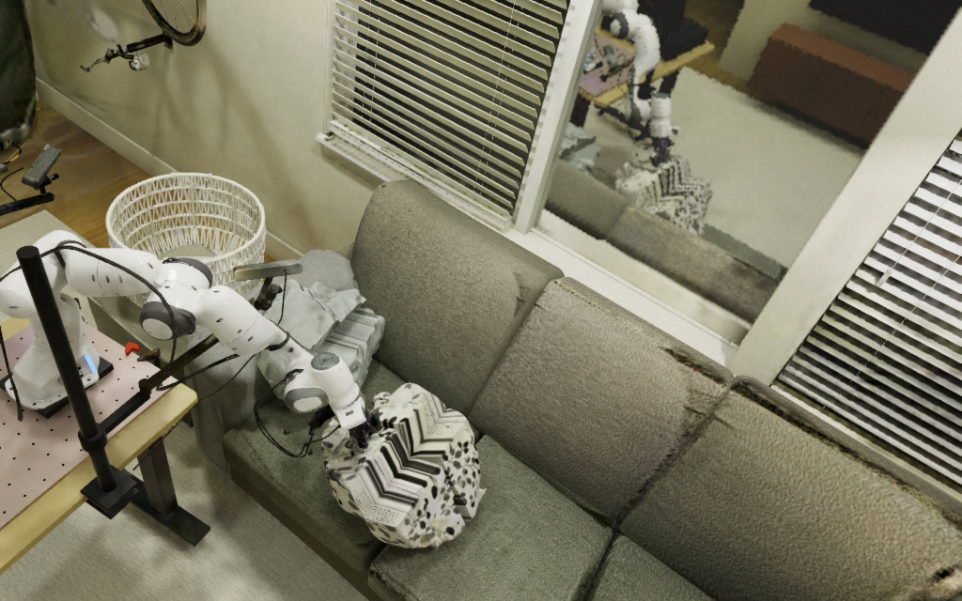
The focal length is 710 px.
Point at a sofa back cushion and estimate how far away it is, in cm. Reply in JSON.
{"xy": [453, 286], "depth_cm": 232.7}
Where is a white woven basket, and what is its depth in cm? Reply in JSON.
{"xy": [256, 245], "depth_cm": 244.8}
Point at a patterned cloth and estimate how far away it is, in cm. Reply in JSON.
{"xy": [395, 461], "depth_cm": 199.1}
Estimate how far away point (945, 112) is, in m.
1.563
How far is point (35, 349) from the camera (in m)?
1.776
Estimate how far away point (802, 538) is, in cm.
197.6
